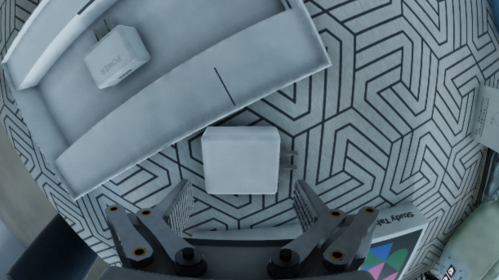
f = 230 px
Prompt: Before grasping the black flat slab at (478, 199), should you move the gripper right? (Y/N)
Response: Y

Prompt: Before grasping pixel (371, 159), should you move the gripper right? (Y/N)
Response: Y

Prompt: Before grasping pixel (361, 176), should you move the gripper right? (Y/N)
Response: Y

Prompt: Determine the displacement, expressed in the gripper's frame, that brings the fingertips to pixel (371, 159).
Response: Move the gripper 12.3 cm right, 1.6 cm up and 2.4 cm forward.

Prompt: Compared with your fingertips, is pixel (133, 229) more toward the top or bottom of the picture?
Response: Pixel (133, 229) is nearer the bottom of the picture than the fingertips.

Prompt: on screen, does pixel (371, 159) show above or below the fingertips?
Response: In the image, pixel (371, 159) is above the fingertips.

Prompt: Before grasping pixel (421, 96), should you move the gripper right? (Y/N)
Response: Y

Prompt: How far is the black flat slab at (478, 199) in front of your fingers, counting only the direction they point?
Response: About 2.8 cm.

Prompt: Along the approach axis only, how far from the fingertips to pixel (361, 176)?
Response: 2.7 cm from the fingertips.

